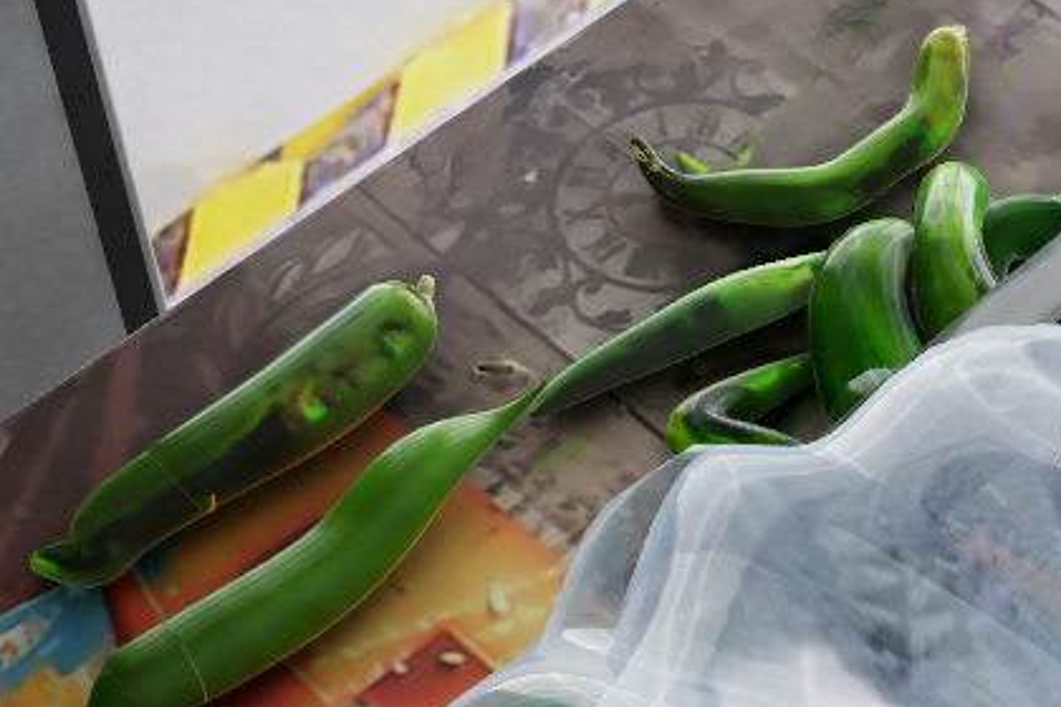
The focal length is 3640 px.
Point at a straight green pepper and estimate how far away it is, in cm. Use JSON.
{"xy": [246, 422], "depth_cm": 98.2}
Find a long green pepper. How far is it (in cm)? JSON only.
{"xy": [418, 486], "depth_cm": 96.9}
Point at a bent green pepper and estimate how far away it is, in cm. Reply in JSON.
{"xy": [943, 56], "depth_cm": 107.2}
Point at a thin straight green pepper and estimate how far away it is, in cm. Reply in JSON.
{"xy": [703, 326], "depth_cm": 101.5}
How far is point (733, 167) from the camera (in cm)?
106.9
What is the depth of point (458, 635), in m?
0.967
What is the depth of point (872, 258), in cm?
100.6
